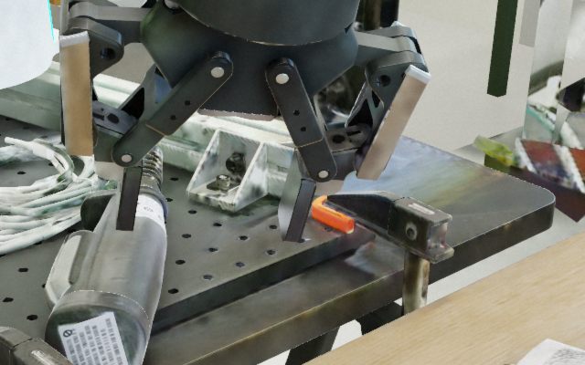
[request] how far away is the spot at (116, 326) from the camera in this shot
Measure in cm.
[reply] 53.7 cm
[request] closest to cam between the spot at (312, 41) and the spot at (67, 225)?
[reply] the spot at (312, 41)
[request] Which of the spot at (37, 261) and the spot at (366, 69) is at the front, depth-wise?
[reply] the spot at (366, 69)
[request] How far is the spot at (366, 69) from the spot at (67, 225) (cm)?
[reply] 31.7 cm
